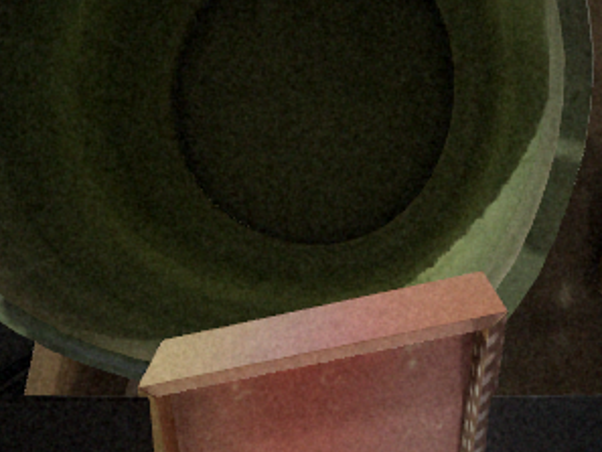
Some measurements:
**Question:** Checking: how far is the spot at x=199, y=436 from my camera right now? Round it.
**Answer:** 8 centimetres

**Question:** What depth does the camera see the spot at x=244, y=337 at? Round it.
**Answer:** 8 centimetres

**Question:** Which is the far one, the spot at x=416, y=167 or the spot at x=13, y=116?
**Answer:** The spot at x=416, y=167

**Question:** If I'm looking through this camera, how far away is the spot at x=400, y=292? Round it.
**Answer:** 8 centimetres

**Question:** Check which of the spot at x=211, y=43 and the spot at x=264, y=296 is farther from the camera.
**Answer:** The spot at x=211, y=43

